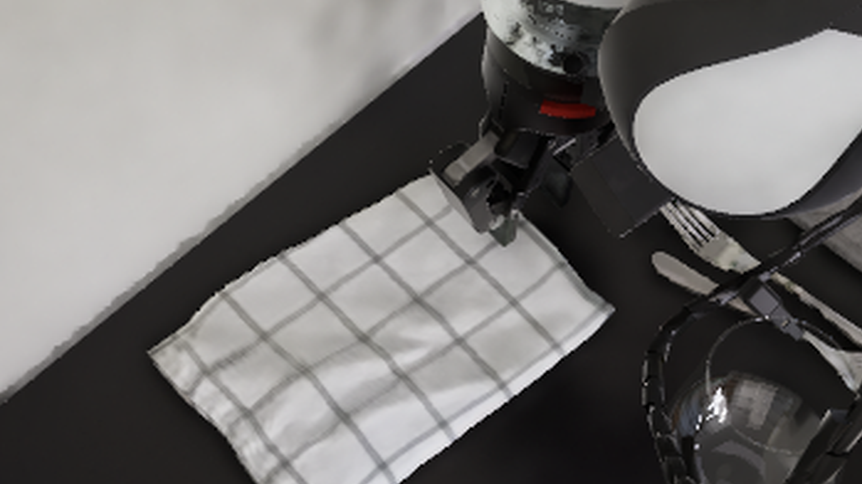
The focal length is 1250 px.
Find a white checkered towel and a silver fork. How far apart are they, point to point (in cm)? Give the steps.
White checkered towel: pixel (431, 346), depth ≈ 67.7 cm
Silver fork: pixel (734, 260), depth ≈ 72.6 cm
Gap across the image ≈ 17.8 cm
Depth gap = 72.6 - 67.7 = 4.9 cm
Total distance = sqrt(gap across the image^2 + depth gap^2) = sqrt(17.8^2 + 4.9^2) = 18.5 cm
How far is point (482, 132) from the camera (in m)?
0.613
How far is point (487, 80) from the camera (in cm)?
59.6
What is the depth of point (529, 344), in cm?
68.3
